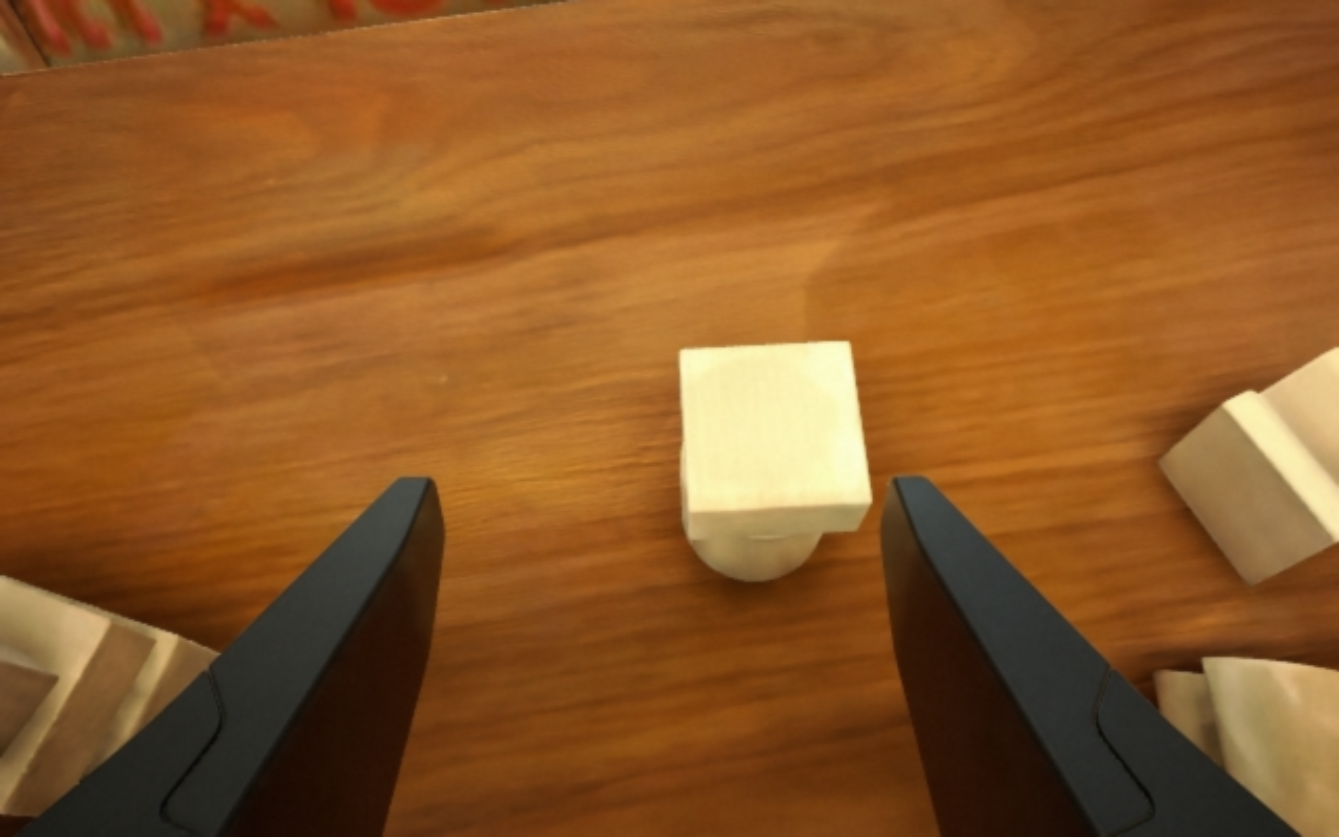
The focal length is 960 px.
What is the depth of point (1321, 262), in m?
0.22
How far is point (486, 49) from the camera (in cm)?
25.2
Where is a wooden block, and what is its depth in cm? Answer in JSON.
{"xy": [793, 411], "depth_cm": 15.7}
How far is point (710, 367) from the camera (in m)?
0.16
